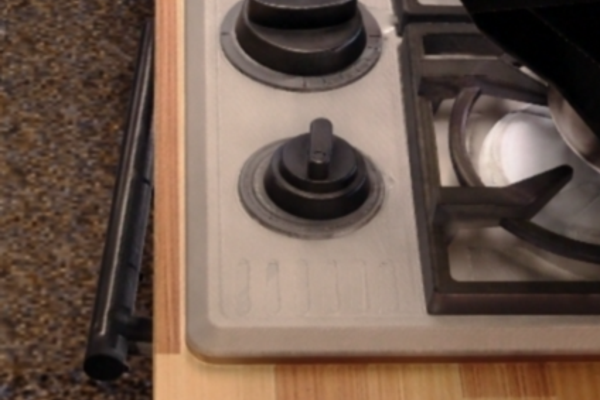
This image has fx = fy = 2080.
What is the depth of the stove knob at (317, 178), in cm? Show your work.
Physical size ≈ 3.2 cm
Opposite edges: (284, 144), (350, 213)
Size in the image = √((350 - 284)² + (213 - 144)²) = 95 px
Distance = focal length · physical size / size in the image = 2080 · 3.2 / 95 = 70.1 cm
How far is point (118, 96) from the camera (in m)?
1.537
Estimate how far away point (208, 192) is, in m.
0.698
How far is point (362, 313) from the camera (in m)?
0.667
